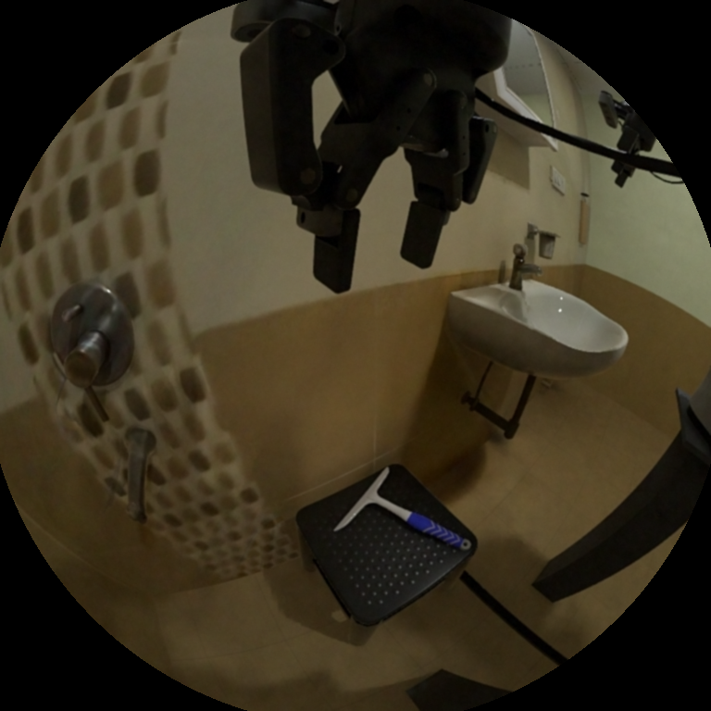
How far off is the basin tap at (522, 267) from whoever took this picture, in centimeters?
55.3
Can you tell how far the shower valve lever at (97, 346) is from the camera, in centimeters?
19.9
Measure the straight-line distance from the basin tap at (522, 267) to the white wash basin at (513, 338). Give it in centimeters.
27.9
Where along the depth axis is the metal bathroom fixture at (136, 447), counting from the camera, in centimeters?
26.7
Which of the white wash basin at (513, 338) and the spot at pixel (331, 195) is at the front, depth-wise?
spot at pixel (331, 195)
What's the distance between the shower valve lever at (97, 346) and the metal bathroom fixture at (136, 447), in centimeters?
16.4
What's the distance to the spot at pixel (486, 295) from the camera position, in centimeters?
52.5
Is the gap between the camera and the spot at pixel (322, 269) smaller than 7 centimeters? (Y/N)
N
